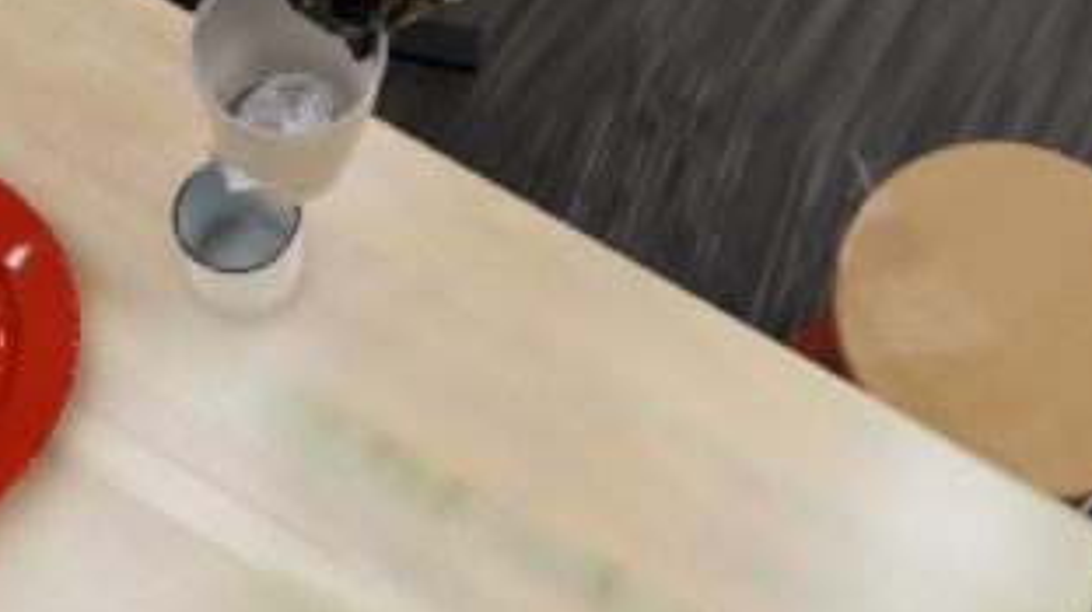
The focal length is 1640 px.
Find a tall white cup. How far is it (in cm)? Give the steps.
Pixel: (285, 127)
Edge pixels: (186, 56), (370, 117)
Span in the image = √((370 − 186)² + (117 − 56)²) = 194 px
Real span ≈ 9.9 cm
Depth = focal length × real span ÷ span in the image = 1640 × 9.9 ÷ 194 = 83.7 cm
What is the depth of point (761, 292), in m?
2.174
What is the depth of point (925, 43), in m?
2.365
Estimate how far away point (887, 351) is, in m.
1.428
